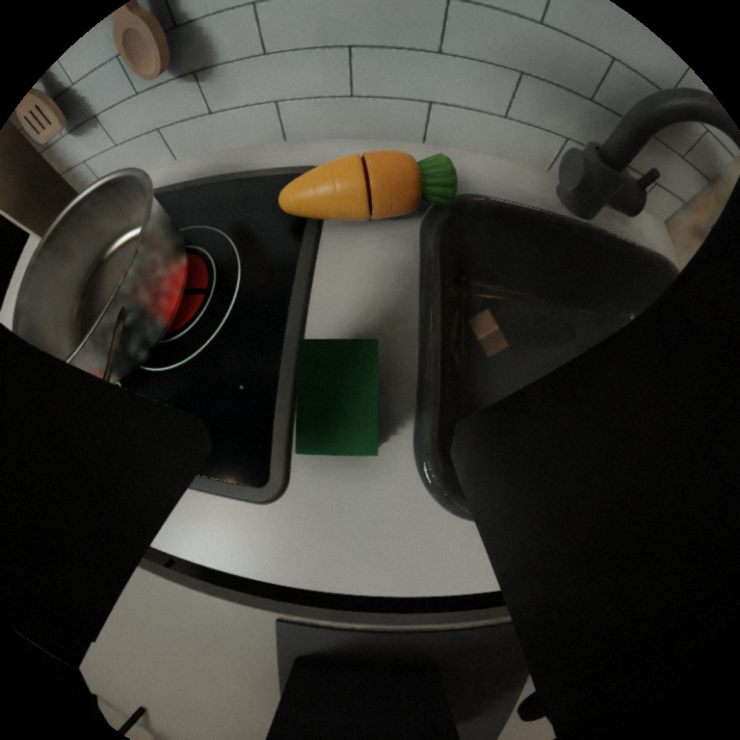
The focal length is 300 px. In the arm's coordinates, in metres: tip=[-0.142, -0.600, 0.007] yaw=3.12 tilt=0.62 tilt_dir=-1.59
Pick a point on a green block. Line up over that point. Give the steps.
Green block: at (345, 411)
Spot straight below the gripper: (328, 438)
Error right in the picture ≈ 0.005 m
Error up in the picture ≈ 0.009 m
Picture right, in the arm's axes = (cos(yaw), sin(yaw)) = (cos(3.12), sin(3.12)) = (-1.000, 0.022)
Picture up, in the arm's axes = (-sin(yaw), cos(yaw)) = (-0.022, -1.000)
Move = error right × picture right + error up × picture up = 0.005 × (-1.000, 0.022) + 0.009 × (-0.022, -1.000) = (-0.005, -0.009) m
Goal = tip + move = (-0.142, -0.600) + (-0.005, -0.009) = (-0.147, -0.609) m
Length of the move = √((-0.005)² + (-0.009)²) = 0.010 m
Already lined up (within 0.02 m)? 0.010 < 0.02, so yes
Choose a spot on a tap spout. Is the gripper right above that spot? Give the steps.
Tap spout: at (613, 148)
Spot straight below the gripper: (328, 438)
Error right in the picture ≈ 0.155 m
Error up in the picture ≈ 0.149 m
Picture right, in the arm's axes = (cos(yaw), sin(yaw)) = (cos(3.12), sin(3.12)) = (-1.000, 0.022)
Picture up, in the arm's axes = (-sin(yaw), cos(yaw)) = (-0.022, -1.000)
Move = error right × picture right + error up × picture up = 0.155 × (-1.000, 0.022) + 0.149 × (-0.022, -1.000) = (-0.158, -0.146) m
Goal = tip + move = (-0.142, -0.600) + (-0.158, -0.146) = (-0.300, -0.746) m
Length of the move = √((-0.158)² + (-0.146)²) = 0.215 m
Lined up (within 0.02 m)? 0.215 ≥ 0.02, so no
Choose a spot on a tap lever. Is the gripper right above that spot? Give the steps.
Tap lever: at (647, 180)
Spot straight below the gripper: (328, 438)
Error right in the picture ≈ 0.196 m
Error up in the picture ≈ 0.148 m
Picture right, in the arm's axes = (cos(yaw), sin(yaw)) = (cos(3.12), sin(3.12)) = (-1.000, 0.022)
Picture up, in the arm's axes = (-sin(yaw), cos(yaw)) = (-0.022, -1.000)
Move = error right × picture right + error up × picture up = 0.196 × (-1.000, 0.022) + 0.148 × (-0.022, -1.000) = (-0.199, -0.144) m
Goal = tip + move = (-0.142, -0.600) + (-0.199, -0.144) = (-0.341, -0.744) m
Length of the move = √((-0.199)² + (-0.144)²) = 0.246 m
Lined up (within 0.02 m)? 0.246 ≥ 0.02, so no
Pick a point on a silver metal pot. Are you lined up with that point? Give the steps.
Silver metal pot: at (90, 272)
Spot straight below the gripper: (328, 438)
Error right in the picture ≈ -0.187 m
Error up in the picture ≈ 0.100 m
Picture right, in the arm's axes = (cos(yaw), sin(yaw)) = (cos(3.12), sin(3.12)) = (-1.000, 0.022)
Picture up, in the arm's axes = (-sin(yaw), cos(yaw)) = (-0.022, -1.000)
Move = error right × picture right + error up × picture up = -0.187 × (-1.000, 0.022) + 0.100 × (-0.022, -1.000) = (0.185, -0.104) m
Goal = tip + move = (-0.142, -0.600) + (0.185, -0.104) = (0.043, -0.704) m
Length of the move = √(0.185² + (-0.104)²) = 0.212 m
Lined up (within 0.02 m)? 0.212 ≥ 0.02, so no
